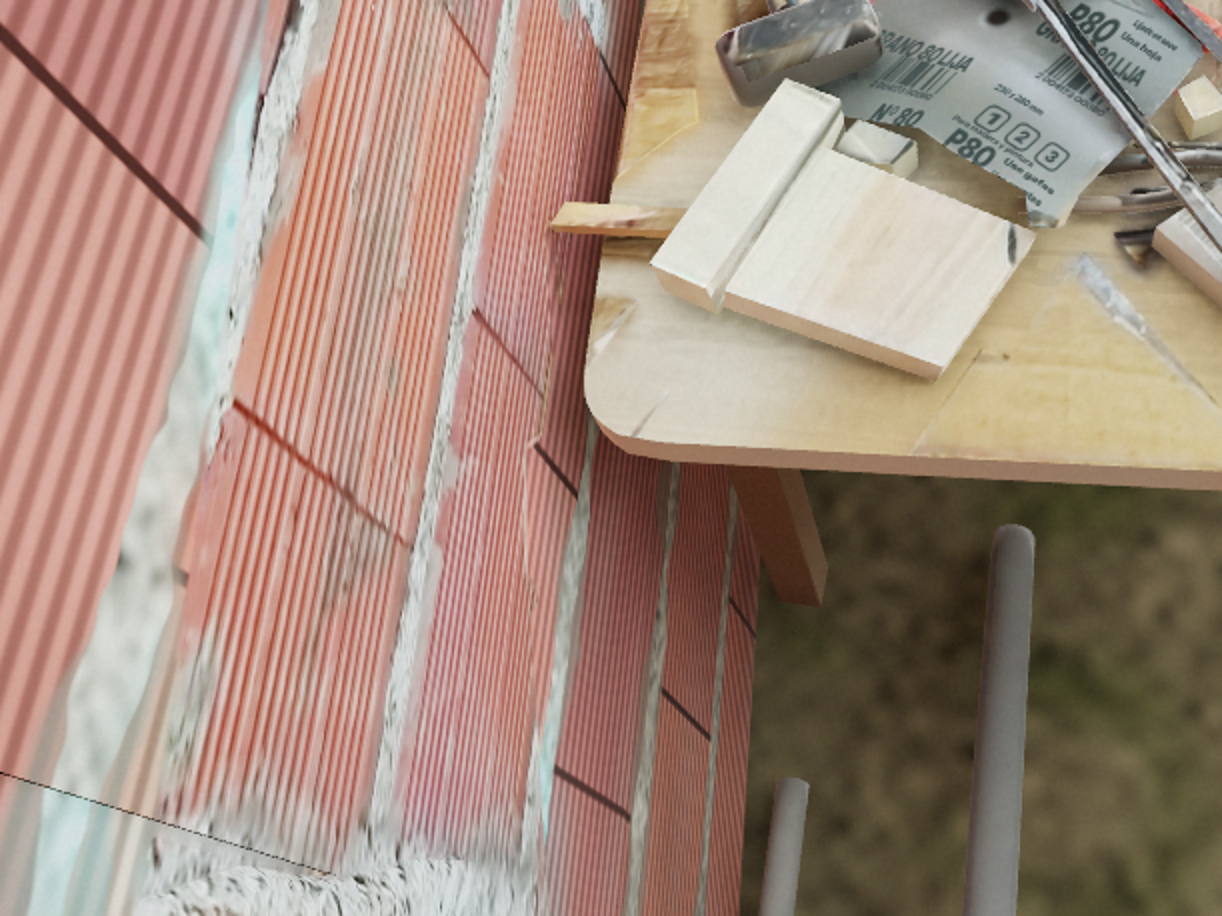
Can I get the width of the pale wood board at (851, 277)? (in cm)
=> ~14.5 centimeters
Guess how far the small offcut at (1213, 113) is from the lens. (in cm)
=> ~95.0 centimeters
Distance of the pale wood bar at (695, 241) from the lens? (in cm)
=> ~91.2 centimeters
